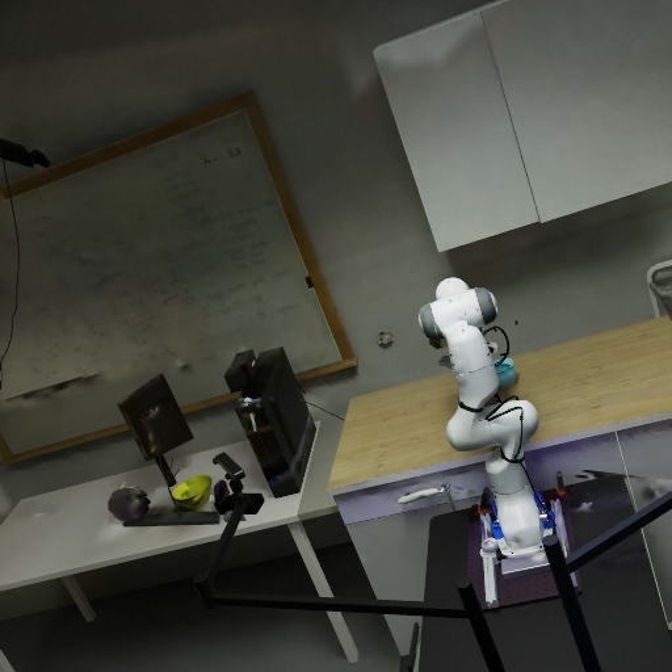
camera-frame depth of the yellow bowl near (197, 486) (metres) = 3.30
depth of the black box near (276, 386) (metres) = 3.10
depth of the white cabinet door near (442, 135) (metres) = 2.82
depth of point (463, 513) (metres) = 2.55
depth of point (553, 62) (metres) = 2.69
